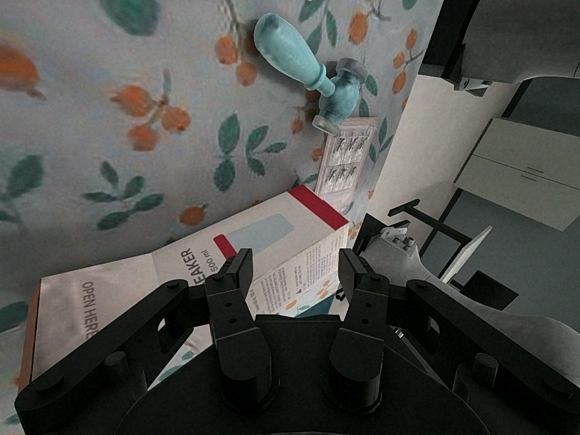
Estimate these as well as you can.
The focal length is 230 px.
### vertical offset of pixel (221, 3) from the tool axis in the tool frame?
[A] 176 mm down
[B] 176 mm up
[B] 176 mm up

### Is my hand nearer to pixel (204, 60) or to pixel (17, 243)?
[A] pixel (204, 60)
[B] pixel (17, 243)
[A] pixel (204, 60)

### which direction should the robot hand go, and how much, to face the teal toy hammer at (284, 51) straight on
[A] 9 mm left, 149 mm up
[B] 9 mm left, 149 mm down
[A] 9 mm left, 149 mm up

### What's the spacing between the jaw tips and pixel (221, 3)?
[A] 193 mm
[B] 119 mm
[A] 193 mm

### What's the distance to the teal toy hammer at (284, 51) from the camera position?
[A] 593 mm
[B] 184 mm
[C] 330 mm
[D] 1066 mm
[B] 184 mm

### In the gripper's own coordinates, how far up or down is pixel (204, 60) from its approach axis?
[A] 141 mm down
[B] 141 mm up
[B] 141 mm up

